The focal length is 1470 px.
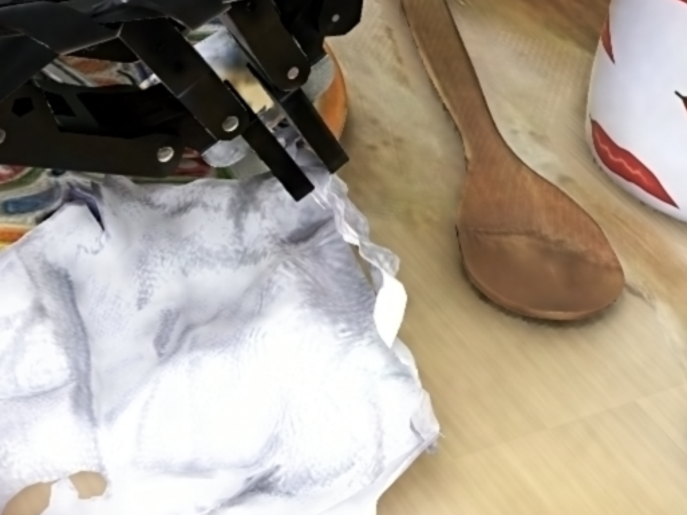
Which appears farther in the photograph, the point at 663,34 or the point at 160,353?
the point at 663,34

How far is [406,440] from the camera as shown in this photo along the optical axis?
1.447 feet

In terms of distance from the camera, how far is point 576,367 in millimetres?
545

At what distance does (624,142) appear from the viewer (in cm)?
63.2

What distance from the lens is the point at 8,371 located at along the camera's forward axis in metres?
0.480

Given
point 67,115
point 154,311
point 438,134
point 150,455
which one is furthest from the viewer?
point 438,134

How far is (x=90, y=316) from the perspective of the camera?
1.671 ft

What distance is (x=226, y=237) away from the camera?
50.6 cm

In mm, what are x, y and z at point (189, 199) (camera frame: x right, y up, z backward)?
(-54, 20, -517)

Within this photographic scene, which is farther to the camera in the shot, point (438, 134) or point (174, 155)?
point (438, 134)

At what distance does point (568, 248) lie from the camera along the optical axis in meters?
0.591

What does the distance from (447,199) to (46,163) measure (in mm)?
275

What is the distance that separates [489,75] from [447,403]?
24.3cm

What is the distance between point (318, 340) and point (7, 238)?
0.130m

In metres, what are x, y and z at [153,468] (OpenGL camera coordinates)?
(-0.059, -0.066, -0.463)

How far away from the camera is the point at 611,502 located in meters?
0.491

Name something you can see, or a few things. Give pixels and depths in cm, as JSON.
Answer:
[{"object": "wooden spoon", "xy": [576, 266], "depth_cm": 58.1}]

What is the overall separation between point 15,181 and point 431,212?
0.549ft
